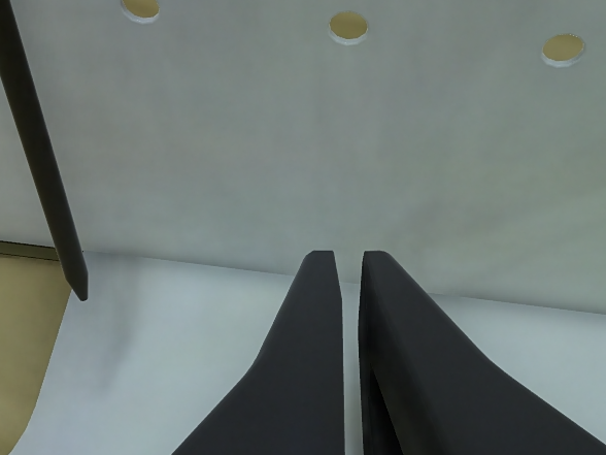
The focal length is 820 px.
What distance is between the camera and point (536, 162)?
4.53 inches

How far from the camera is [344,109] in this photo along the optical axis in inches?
4.39

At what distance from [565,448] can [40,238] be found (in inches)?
4.38

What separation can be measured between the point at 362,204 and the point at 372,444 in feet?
0.146

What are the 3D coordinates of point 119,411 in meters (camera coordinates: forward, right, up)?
(0.132, -0.030, -0.029)

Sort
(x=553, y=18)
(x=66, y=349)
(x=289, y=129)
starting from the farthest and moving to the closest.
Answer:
(x=66, y=349) > (x=289, y=129) > (x=553, y=18)

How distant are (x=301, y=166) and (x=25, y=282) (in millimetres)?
58

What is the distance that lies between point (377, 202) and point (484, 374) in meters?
0.061

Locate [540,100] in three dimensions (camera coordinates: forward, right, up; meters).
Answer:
(0.106, 0.030, 0.016)

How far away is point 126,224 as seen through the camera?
0.139 meters

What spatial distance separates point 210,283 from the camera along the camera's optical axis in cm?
14.4

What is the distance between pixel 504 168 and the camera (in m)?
0.117

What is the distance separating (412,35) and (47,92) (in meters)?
0.052

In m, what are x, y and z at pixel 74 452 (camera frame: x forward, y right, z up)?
(0.128, -0.036, -0.035)

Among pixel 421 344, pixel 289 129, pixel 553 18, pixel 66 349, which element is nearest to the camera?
pixel 421 344

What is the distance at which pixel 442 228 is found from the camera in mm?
129

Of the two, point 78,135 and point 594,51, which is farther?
point 78,135

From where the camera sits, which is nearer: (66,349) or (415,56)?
(415,56)

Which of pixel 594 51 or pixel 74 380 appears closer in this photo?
pixel 594 51

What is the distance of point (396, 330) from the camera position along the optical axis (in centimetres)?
7.6

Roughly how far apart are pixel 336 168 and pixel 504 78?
0.094 ft

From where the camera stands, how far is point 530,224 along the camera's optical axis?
0.126 metres

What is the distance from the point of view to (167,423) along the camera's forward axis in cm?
13.1
